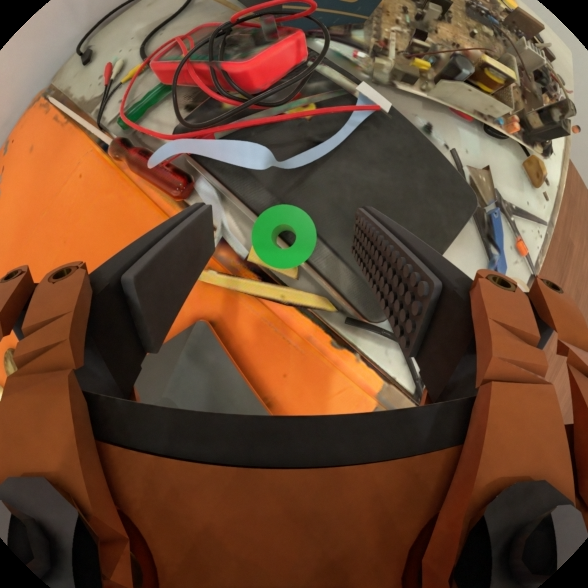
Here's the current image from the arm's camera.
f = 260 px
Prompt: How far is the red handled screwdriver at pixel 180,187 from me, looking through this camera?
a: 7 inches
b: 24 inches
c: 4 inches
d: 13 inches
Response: a: 7 inches

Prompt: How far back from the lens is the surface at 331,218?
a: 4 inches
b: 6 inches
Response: b: 6 inches

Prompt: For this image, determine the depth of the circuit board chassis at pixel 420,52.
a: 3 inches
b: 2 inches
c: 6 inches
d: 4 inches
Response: c: 6 inches

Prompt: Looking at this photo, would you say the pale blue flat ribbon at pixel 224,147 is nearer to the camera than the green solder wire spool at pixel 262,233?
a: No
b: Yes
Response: b: Yes

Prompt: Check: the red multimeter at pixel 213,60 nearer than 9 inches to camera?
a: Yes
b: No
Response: a: Yes

